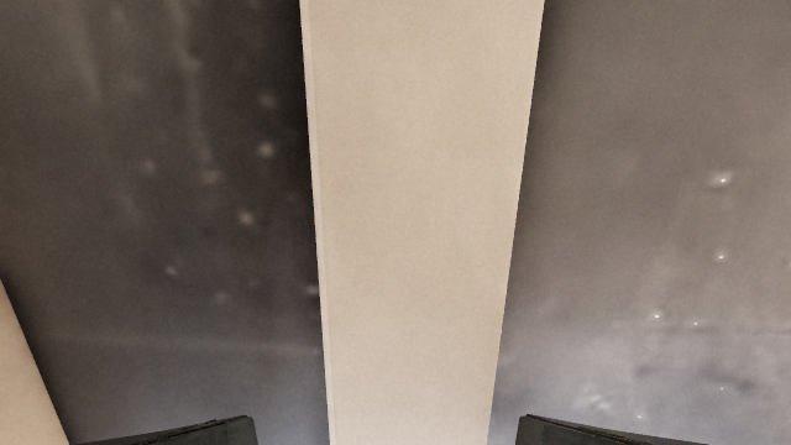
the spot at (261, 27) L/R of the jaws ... Left
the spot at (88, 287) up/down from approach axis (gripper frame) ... 31 millimeters up
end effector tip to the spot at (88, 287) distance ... 84 millimeters
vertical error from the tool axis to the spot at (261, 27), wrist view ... 93 millimeters up
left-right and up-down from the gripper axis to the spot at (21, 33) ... 74 millimeters left / 92 millimeters up
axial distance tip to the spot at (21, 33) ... 8 millimeters
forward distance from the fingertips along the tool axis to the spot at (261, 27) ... 6 millimeters
